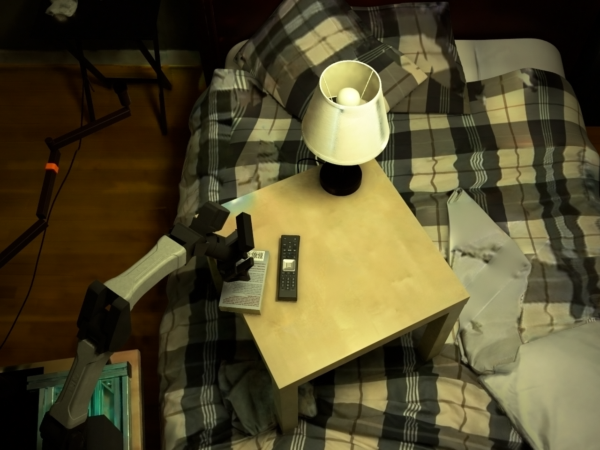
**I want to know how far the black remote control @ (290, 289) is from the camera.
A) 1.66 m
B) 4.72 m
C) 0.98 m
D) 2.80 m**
A

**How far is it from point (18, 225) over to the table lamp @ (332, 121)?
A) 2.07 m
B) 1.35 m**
A

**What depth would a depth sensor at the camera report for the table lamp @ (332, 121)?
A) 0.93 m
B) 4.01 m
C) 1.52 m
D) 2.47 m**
C

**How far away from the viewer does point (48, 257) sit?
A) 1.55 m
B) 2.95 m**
B

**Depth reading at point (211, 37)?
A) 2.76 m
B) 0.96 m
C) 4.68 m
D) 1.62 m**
A

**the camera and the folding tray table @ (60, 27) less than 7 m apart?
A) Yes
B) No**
A

